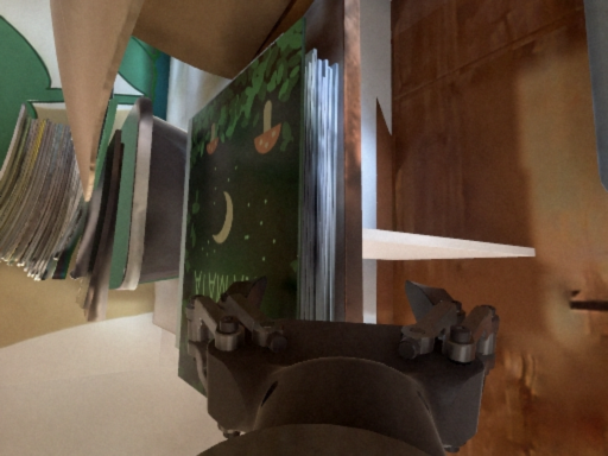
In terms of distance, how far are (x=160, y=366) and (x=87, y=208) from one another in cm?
45.3

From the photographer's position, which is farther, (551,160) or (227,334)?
(551,160)

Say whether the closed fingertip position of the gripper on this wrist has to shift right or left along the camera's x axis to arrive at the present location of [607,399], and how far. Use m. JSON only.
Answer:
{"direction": "right", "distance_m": 0.554}

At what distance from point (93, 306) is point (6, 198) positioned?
0.640 ft

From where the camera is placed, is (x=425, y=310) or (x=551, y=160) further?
(x=551, y=160)

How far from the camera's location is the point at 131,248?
0.372 metres

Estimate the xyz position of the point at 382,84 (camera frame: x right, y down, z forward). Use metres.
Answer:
(0.260, -0.470, 1.202)

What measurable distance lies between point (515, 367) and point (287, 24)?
0.856 metres

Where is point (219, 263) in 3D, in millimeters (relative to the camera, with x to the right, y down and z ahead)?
(-73, 30, 313)

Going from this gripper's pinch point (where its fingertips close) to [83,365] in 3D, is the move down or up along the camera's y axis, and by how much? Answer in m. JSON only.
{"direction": "down", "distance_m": 0.217}

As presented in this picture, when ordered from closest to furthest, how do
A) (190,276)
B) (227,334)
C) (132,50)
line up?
(227,334) < (190,276) < (132,50)

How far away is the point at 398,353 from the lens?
12.4cm

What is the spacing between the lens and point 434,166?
1057 mm

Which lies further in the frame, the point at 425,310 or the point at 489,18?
the point at 489,18

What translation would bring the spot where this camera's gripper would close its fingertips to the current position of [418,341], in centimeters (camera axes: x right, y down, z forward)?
(1.7, 0.3, -11.9)

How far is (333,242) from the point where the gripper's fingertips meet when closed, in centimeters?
5.0

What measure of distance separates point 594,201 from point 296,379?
876 millimetres

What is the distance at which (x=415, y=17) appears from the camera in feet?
3.824

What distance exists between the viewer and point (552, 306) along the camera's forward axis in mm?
780

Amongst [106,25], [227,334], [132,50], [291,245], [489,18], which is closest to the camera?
[227,334]

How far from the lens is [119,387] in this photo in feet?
2.296

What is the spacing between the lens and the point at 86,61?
0.211 m

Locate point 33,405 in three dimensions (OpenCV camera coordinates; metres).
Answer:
(-0.462, 0.304, 0.625)

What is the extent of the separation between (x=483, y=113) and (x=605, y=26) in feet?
1.356

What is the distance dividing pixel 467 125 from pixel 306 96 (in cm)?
84.6

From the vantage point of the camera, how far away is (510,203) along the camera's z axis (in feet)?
2.860

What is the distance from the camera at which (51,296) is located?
653 millimetres
